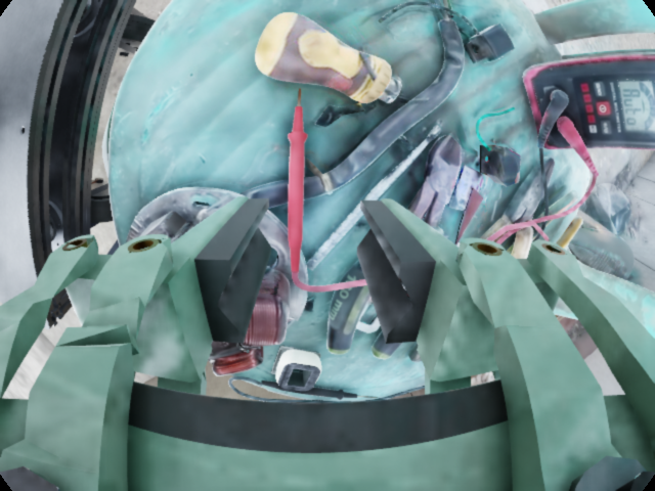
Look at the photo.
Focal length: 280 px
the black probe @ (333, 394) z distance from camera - 0.217 metres.
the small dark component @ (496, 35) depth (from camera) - 0.113 metres.
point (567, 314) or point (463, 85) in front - Point (463, 85).
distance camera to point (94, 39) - 0.189 metres.
